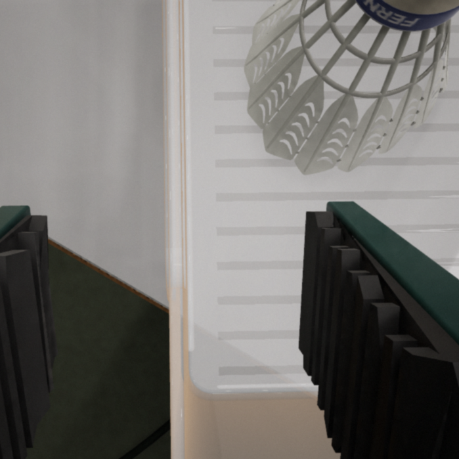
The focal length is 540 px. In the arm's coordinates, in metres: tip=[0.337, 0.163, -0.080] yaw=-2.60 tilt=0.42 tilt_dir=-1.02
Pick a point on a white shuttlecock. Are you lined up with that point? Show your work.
White shuttlecock: at (399, 20)
Where the gripper would land: (182, 282)
Gap right in the picture ≈ 0.042 m
Gap up in the picture ≈ 0.051 m
Picture right, in the arm's axes = (cos(yaw), sin(yaw)) = (cos(-2.60), sin(-2.60)) = (-0.857, -0.516)
Picture up, in the arm's axes = (-sin(yaw), cos(yaw)) = (0.516, -0.857)
Move = gap right · picture right + gap up · picture up = 0.042 · (-0.857, -0.516) + 0.051 · (0.516, -0.857) = (-0.010, -0.065) m
Target = tip + move = (0.337, 0.163) + (-0.010, -0.065) = (0.327, 0.098) m
Distance to move = √((-0.010)² + (-0.065)²) = 0.066 m
Lined up (within 0.02 m)? 0.066 ≥ 0.02, so no
